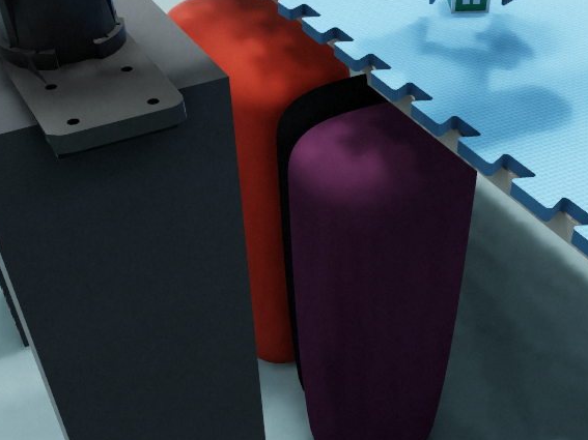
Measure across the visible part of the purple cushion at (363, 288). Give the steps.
Actual size ≈ 16.5 cm
Endpoints: (294, 288), (460, 288)
Size in pixels = 460 − 294 = 166 px
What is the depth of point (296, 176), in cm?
70.8
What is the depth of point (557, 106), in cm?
57.5
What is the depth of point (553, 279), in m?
1.206
